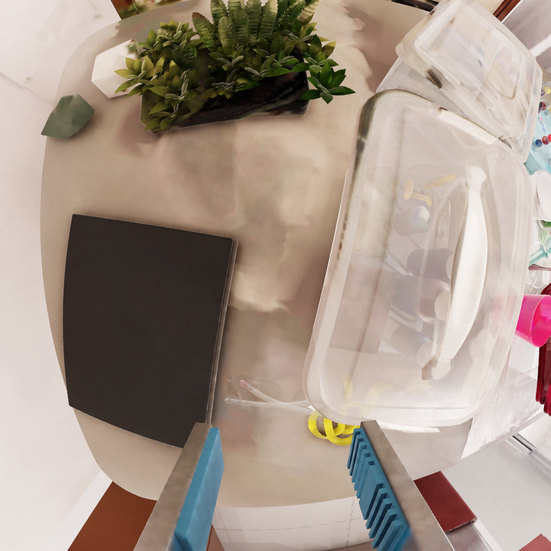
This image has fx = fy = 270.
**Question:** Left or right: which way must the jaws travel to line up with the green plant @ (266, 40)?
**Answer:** left

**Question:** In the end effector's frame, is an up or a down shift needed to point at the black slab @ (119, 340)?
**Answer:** down

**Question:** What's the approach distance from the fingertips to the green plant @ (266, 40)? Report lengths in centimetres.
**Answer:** 14.2 centimetres

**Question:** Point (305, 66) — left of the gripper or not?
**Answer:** no

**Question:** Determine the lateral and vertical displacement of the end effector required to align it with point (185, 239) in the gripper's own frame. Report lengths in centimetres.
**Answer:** left 9.4 centimetres and up 8.3 centimetres

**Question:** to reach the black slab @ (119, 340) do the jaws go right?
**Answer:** no

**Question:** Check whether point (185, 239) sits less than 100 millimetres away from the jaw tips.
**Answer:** no

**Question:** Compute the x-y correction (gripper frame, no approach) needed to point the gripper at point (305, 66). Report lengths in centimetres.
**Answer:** right 2.3 centimetres and up 24.5 centimetres

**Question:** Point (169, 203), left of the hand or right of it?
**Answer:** left

